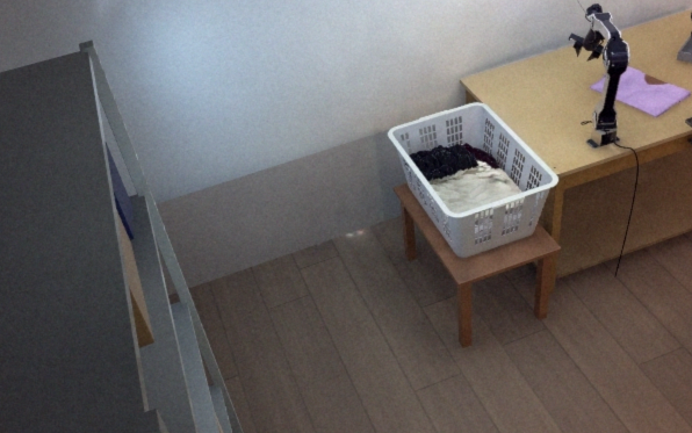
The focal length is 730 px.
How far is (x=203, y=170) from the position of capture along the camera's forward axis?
9.893 ft

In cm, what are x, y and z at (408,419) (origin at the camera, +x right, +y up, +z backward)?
(23.1, -75.6, -270.7)

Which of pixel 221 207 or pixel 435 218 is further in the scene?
pixel 221 207

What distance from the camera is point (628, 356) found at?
2799 millimetres

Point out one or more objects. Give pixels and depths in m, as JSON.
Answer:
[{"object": "white laundry basket", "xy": [471, 135], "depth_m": 3.080}]

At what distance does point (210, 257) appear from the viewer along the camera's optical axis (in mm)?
3304

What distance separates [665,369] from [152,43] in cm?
224.7

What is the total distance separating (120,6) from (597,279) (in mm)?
2188

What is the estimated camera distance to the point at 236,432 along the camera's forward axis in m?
2.469

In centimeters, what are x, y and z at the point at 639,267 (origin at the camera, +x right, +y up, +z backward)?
(125.7, -21.9, -313.3)

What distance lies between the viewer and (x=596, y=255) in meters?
3.095

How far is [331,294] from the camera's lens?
3232 mm

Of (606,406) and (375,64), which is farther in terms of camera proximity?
(375,64)

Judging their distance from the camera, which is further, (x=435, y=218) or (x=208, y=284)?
(x=208, y=284)

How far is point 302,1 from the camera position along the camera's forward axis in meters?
2.730

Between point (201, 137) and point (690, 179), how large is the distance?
7.313ft

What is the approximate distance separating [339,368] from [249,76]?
1.215 metres

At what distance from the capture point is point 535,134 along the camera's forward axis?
9.259ft
